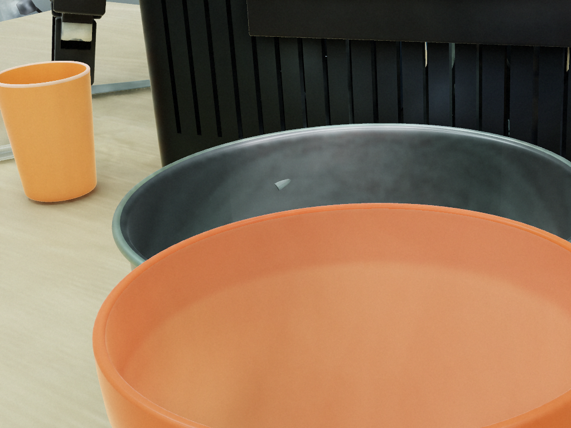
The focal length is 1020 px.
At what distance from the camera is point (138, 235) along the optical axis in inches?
10.65

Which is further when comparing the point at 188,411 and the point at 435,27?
the point at 435,27

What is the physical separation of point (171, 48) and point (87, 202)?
7.5 cm

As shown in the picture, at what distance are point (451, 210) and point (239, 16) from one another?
9.29 inches

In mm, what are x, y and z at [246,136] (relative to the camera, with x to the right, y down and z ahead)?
(-16, -31, 413)

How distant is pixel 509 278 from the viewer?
170 mm

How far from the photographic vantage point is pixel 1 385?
0.295 meters

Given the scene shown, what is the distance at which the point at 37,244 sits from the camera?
39.2cm

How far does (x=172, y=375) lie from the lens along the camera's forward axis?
166 mm

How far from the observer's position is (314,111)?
1.293 feet

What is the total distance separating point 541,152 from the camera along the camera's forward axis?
0.920 feet

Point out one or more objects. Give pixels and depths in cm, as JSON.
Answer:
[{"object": "small orange cup", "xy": [37, 139], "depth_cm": 41.7}]

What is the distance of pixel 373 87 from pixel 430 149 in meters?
0.078

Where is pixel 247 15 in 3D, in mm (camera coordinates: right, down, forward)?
(-14, -75, 383)

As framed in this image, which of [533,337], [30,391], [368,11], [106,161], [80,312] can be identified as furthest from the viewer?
[106,161]

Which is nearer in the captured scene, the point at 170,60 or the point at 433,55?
the point at 433,55

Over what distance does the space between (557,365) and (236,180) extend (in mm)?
162

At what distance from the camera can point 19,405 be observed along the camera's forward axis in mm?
284
